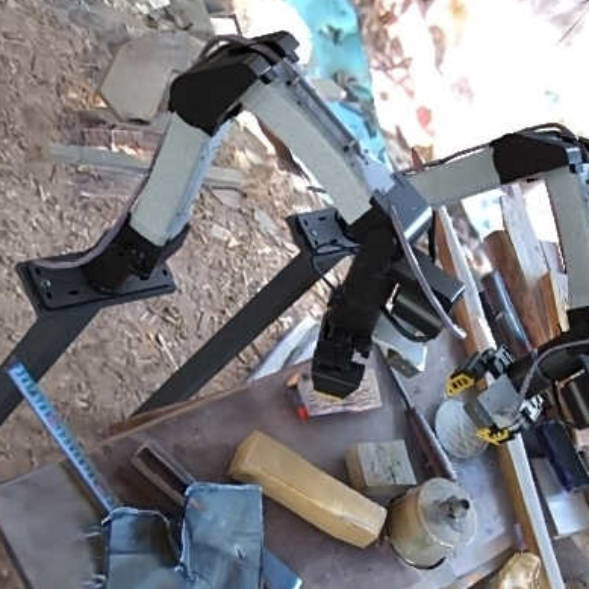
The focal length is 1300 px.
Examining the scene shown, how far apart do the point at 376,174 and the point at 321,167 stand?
0.193 feet

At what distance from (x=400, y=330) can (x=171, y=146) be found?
334mm

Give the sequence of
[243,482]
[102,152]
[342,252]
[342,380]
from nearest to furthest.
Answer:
[342,380], [243,482], [342,252], [102,152]

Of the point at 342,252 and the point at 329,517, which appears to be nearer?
the point at 329,517

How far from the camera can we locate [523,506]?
189.8 cm

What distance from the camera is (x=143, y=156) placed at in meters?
2.894

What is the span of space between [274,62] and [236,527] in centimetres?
56.9

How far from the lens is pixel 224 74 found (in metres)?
1.380

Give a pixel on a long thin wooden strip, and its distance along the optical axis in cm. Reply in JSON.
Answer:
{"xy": [539, 536], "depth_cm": 187.8}

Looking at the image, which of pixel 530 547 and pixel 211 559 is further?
pixel 530 547

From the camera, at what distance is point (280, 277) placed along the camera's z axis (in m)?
2.125

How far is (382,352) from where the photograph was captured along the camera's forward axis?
191.7 centimetres

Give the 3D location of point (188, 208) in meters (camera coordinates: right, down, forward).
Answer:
(-0.127, -0.103, 1.575)

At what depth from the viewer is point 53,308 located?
5.382 feet

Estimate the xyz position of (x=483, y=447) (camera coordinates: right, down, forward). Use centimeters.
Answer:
(28.1, 22.7, 192.2)

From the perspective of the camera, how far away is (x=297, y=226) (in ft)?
6.419

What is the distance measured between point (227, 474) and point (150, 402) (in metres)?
0.817

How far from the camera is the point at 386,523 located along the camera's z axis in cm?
176.9

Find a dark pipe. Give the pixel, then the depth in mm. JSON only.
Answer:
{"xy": [492, 289], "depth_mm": 2096}
